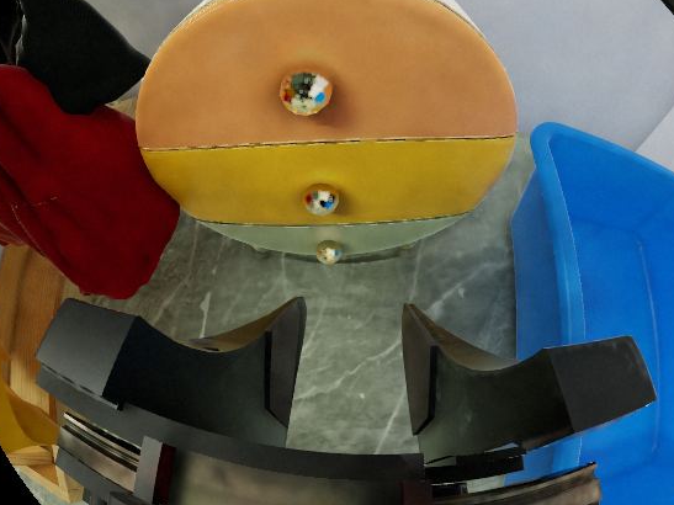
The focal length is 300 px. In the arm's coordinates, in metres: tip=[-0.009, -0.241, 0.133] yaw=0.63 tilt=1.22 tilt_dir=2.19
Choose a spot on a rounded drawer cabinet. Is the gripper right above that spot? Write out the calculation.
Rounded drawer cabinet: pixel (333, 76)
Where the gripper would land: (354, 335)
Offset right in the picture ≈ -0.012 m
Offset up in the picture ≈ 0.068 m
Picture right, in the arm's axes = (cos(yaw), sin(yaw)) = (cos(0.63), sin(0.63)) = (0.808, 0.589)
Picture up, in the arm's axes = (-sin(yaw), cos(yaw)) = (-0.589, 0.808)
Move = offset right × picture right + offset up × picture up = -0.012 × (0.808, 0.589) + 0.068 × (-0.589, 0.808) = (-0.050, 0.048) m
Target = tip + move = (-0.009, -0.241) + (-0.050, 0.048) = (-0.059, -0.193) m
Distance to move = √((-0.050)² + 0.048²) = 0.069 m
Lined up (within 0.02 m)? 0.069 ≥ 0.02, so no
